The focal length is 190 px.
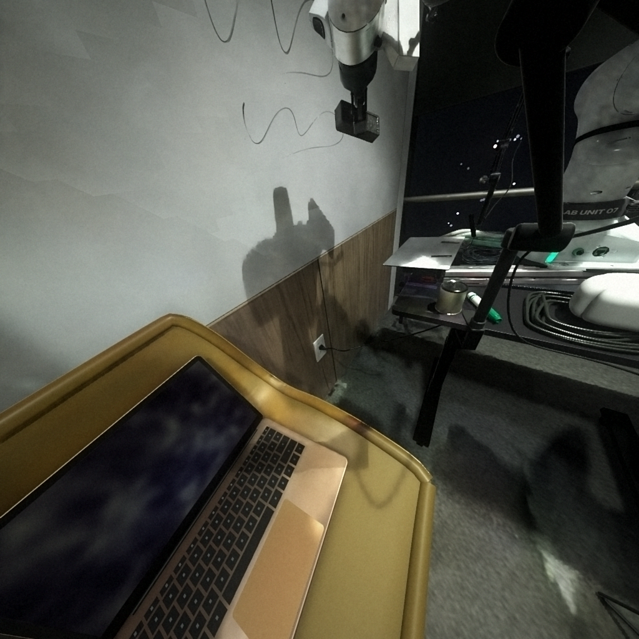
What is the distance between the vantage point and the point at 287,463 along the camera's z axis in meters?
0.354

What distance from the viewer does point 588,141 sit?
1.311 feet

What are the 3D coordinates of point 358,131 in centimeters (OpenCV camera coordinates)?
(9.7, -46.5, 46.6)

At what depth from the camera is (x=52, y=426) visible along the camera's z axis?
25.3cm

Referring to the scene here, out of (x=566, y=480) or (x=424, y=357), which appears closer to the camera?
(x=566, y=480)

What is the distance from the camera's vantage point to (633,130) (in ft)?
1.235

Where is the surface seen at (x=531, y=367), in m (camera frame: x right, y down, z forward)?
(1.364, 0.306, 1.206)

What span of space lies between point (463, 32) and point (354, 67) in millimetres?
1206

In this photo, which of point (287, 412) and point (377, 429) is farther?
point (377, 429)

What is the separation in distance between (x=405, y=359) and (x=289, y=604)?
1344 mm

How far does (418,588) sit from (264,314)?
0.626 metres

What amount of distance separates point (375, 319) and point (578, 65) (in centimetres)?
147.9

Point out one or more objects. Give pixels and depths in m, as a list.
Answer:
- metal container [450,296]: 0.458 m
- black cable coil [618,344]: 0.337 m
- flat white board [429,258]: 0.632 m
- grey cable coil [493,260]: 0.608 m

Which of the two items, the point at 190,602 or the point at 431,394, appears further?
the point at 431,394

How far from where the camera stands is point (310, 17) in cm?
32.8

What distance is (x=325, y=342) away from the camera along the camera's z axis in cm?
104.3

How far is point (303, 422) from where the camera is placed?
41.3cm

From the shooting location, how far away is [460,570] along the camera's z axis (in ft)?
2.190
